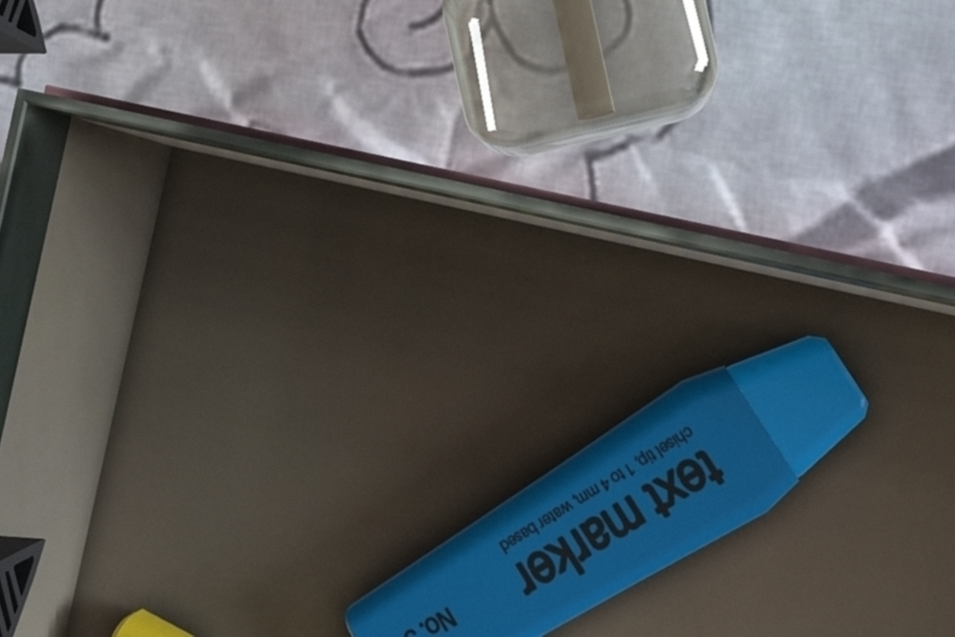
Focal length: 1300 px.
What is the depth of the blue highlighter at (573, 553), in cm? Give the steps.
Real size ~ 2.4 cm
Edges: (528, 485), (604, 600)
Apparent size = sqrt((604 - 528)**2 + (600 - 485)**2) = 138 px
Depth = focal length * real size / apparent size = 1300 * 2.4 / 138 = 22.6 cm
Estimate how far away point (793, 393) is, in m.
0.221
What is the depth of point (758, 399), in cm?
22.2
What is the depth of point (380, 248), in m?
0.244
